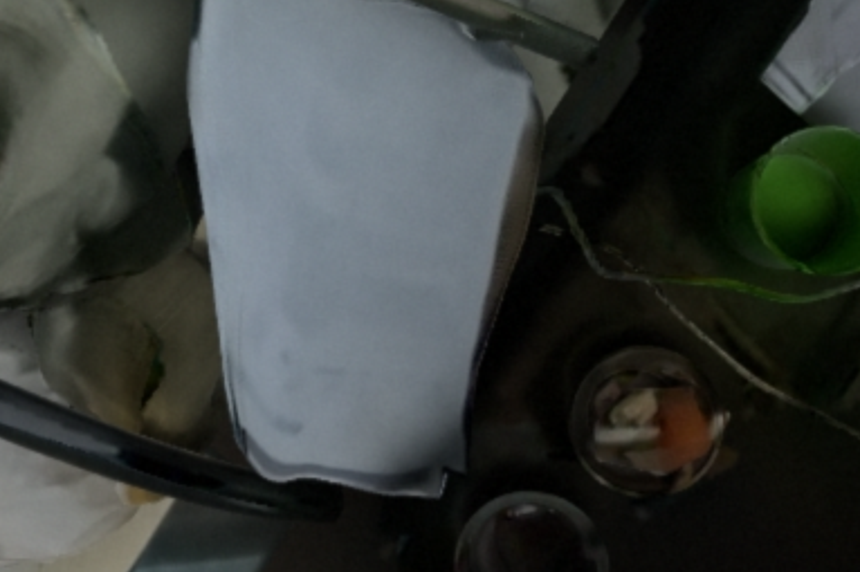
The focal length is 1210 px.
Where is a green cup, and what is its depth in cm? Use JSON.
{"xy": [822, 205], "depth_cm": 76.6}
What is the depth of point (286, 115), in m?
0.371
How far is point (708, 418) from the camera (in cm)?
73.4
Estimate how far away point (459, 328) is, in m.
0.376
